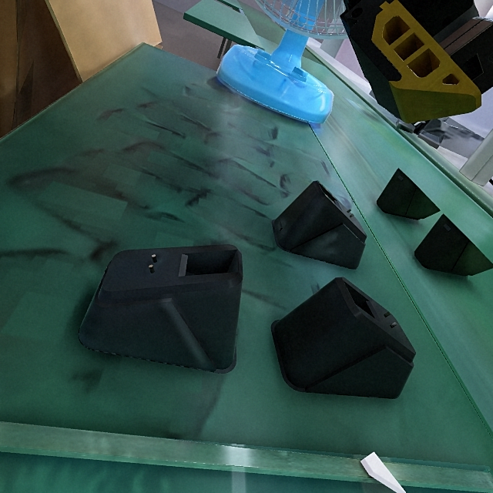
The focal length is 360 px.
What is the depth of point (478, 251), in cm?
32.1
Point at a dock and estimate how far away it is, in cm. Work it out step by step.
Pixel: (129, 310)
Edges: (92, 298), (239, 310)
Size in pixels = sqrt((239 - 92)^2 + (310 - 298)^2) = 147 px
True size ≈ 5.7 cm
Depth = focal length * true size / size in pixels = 360 * 5.7 / 147 = 14.0 cm
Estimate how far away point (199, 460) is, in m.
0.12
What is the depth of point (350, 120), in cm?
83.3
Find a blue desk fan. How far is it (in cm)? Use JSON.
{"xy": [257, 72], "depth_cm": 56.9}
